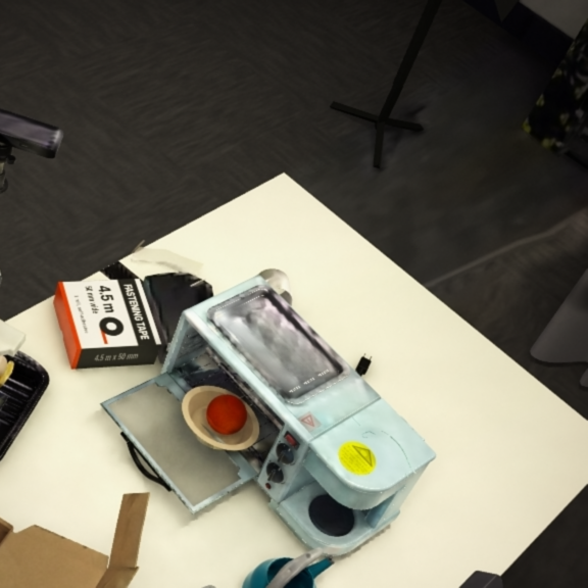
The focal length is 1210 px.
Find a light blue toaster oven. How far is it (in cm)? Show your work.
Location: (356, 458)
Edges: (170, 346), (390, 522)
Apparent span = √((390 - 170)² + (522 - 346)²) = 282 px
Actual span ≈ 47.6 cm
Depth = focal length · actual span / apparent span = 1210 · 47.6 / 282 = 204.2 cm
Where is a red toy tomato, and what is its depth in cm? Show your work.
Location: (223, 407)
Edges: (212, 400), (240, 428)
Apparent span = √((240 - 212)² + (428 - 400)²) = 40 px
Actual span ≈ 6.8 cm
Depth = focal length · actual span / apparent span = 1210 · 6.8 / 40 = 205.7 cm
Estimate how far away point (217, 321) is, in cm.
203.1
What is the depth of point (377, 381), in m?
2.31
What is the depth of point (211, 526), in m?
1.99
